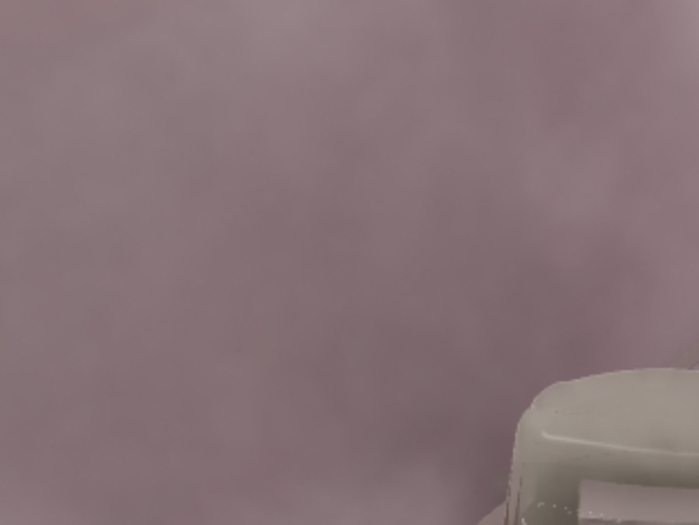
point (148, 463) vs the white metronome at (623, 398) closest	the white metronome at (623, 398)
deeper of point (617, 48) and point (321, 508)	point (321, 508)
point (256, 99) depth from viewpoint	137 mm
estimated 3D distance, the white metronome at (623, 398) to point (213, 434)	111 mm
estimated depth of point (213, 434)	172 mm
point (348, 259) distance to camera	166 mm
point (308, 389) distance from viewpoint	181 mm
